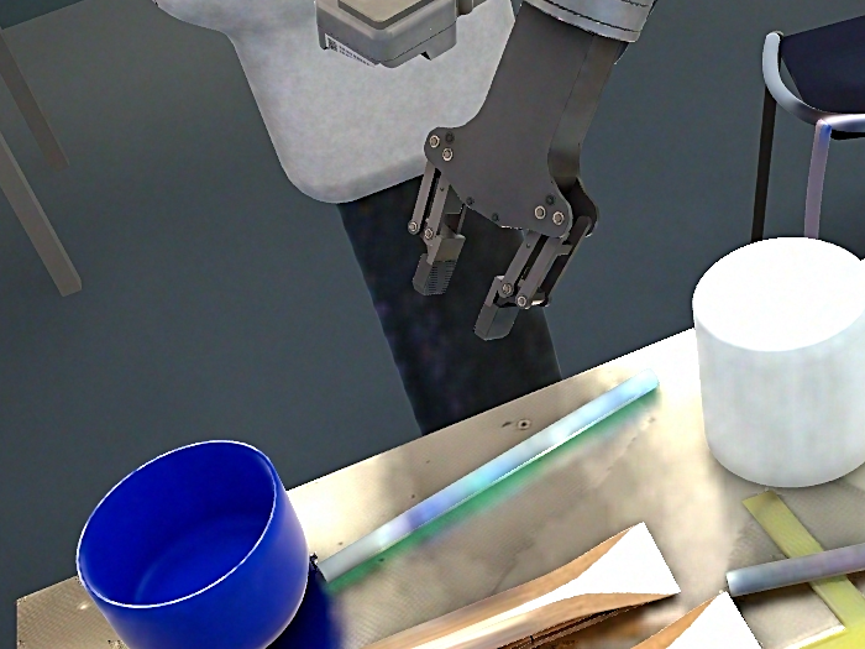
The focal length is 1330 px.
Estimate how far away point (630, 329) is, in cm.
216.5
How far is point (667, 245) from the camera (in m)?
2.309
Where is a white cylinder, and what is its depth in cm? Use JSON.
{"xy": [818, 369], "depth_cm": 67.6}
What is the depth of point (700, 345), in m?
0.711
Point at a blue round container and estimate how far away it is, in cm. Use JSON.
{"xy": [230, 575], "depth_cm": 68.2}
